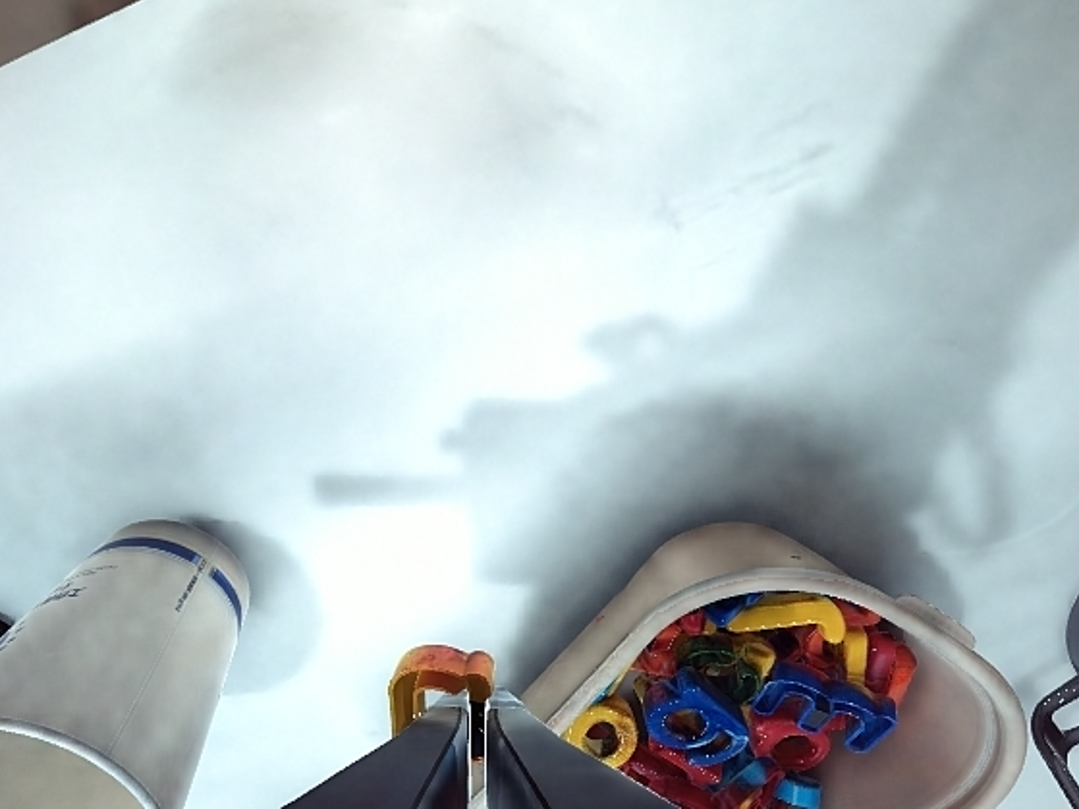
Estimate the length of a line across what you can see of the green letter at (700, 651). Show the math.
Physical span ~ 1.7 cm
Opposite edges: (675, 654), (735, 648)
Apparent span = sqrt((735 - 675)**2 + (654 - 648)**2) = 60 px
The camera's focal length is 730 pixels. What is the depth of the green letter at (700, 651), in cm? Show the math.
Depth = focal length * physical span / apparent span = 730 * 1.7 / 60 = 20.7 cm
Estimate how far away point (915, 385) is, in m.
0.204
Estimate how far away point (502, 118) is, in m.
0.184
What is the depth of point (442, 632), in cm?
24.6
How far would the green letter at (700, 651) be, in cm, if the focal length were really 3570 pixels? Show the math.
Depth = focal length * physical span / apparent span = 3570 * 1.7 / 60 = 101.2 cm
